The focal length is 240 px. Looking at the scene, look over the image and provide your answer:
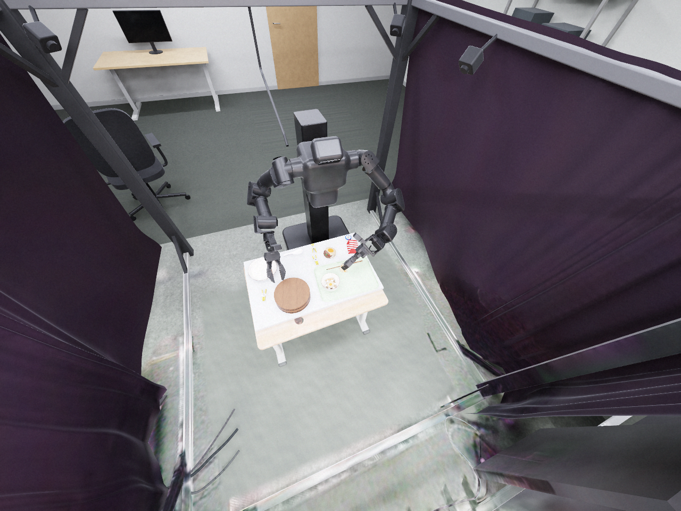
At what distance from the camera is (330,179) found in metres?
1.349

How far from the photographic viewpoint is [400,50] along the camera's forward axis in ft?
5.345

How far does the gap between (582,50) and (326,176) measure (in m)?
1.065

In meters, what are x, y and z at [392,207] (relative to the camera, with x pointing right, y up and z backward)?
(0.319, 0.293, -1.483)

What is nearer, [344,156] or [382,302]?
[344,156]

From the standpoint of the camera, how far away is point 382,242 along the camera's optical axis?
1390 millimetres

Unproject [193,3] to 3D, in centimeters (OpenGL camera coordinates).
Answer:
(-71.6, 122.4, -117.3)

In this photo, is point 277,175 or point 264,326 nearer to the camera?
point 277,175

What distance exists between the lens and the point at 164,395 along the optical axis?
1.661 meters

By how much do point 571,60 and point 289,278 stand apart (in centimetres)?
152.6

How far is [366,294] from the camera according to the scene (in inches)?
59.10

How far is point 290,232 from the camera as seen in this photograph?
2182mm

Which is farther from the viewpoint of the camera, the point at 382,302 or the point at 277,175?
the point at 382,302

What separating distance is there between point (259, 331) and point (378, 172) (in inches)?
44.82

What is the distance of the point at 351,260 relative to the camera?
1.402m

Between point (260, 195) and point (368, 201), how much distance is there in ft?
5.009

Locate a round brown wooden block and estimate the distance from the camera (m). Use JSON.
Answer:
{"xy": [296, 294], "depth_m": 1.406}

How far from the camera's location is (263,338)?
52.24 inches
